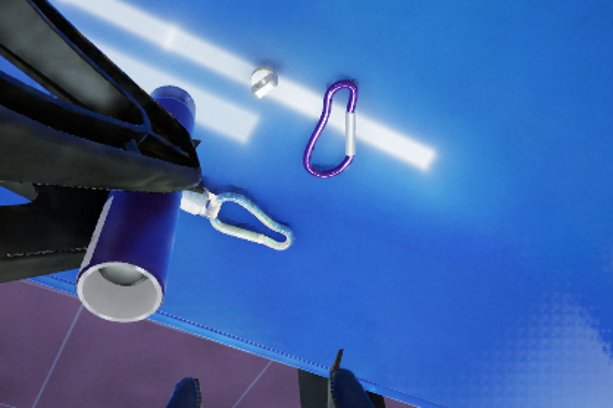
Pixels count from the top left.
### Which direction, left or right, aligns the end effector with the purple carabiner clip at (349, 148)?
Right.

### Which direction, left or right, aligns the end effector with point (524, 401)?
Right.

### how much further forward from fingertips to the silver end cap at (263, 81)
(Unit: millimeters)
132 mm.

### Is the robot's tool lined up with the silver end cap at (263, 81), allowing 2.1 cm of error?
Yes.

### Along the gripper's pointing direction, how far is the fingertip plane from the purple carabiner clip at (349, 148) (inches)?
5 in.

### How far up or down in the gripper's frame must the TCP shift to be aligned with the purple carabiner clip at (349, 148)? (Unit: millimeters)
Down by 22 mm.

